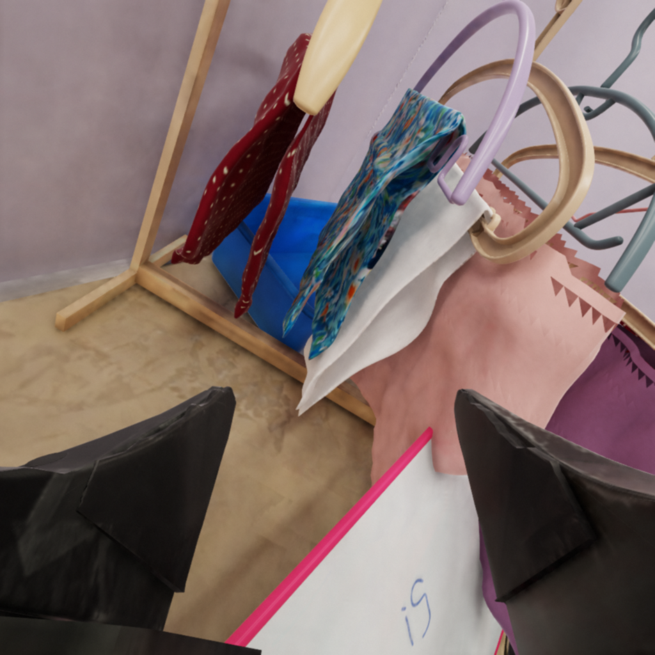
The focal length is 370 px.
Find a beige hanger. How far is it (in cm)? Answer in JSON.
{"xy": [528, 240], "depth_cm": 22.1}
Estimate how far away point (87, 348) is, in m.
0.44
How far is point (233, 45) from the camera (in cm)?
46.4
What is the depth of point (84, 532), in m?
0.07
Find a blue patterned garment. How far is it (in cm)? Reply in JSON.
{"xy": [397, 167], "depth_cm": 26.0}
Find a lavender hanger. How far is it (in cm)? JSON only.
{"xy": [518, 84], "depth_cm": 21.1}
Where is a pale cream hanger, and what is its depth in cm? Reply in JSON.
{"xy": [341, 48], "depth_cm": 18.9}
